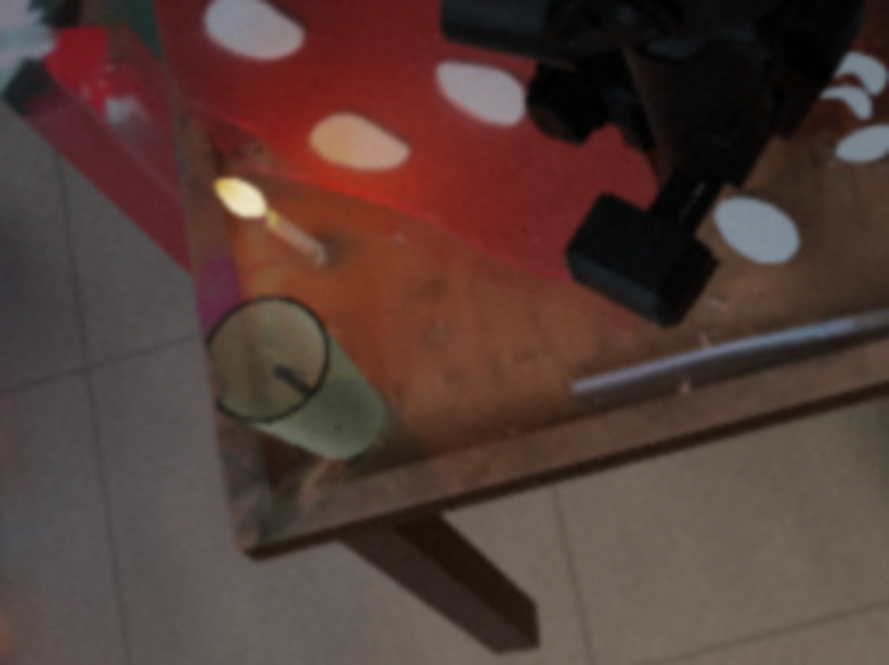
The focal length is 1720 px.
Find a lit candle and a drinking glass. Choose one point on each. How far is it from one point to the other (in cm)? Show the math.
Lit candle: pixel (246, 204), depth ≈ 89.7 cm
Drinking glass: pixel (334, 379), depth ≈ 85.4 cm
Gap across the image ≈ 10.8 cm
Depth gap = 89.7 - 85.4 = 4.3 cm
Total distance = √(gap across the image² + depth gap²) = √(10.8² + 4.3²) = 11.6 cm
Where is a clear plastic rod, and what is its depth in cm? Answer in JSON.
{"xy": [691, 362], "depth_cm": 92.3}
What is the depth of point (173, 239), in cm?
138.1
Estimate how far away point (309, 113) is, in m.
0.984
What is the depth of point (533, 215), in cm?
95.1
